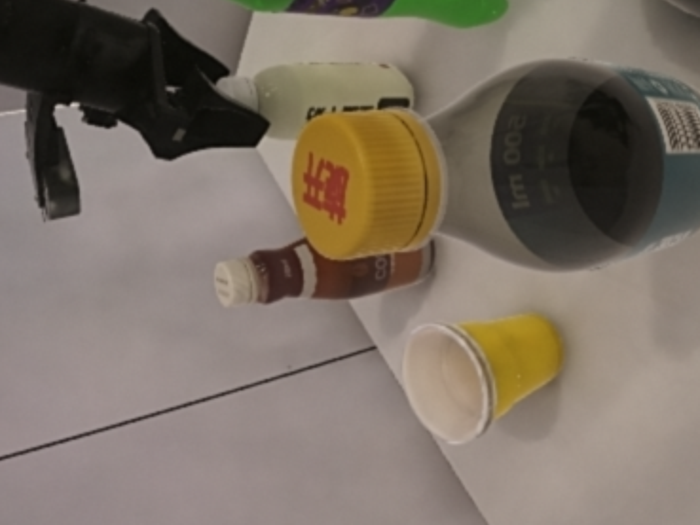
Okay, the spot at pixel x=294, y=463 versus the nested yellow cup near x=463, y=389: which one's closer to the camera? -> The nested yellow cup near x=463, y=389 is nearer.
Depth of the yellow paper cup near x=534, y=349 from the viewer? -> The camera is 14.1 inches from the yellow paper cup near x=534, y=349.
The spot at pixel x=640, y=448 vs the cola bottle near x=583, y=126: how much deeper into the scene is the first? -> Around 8.0 inches deeper.
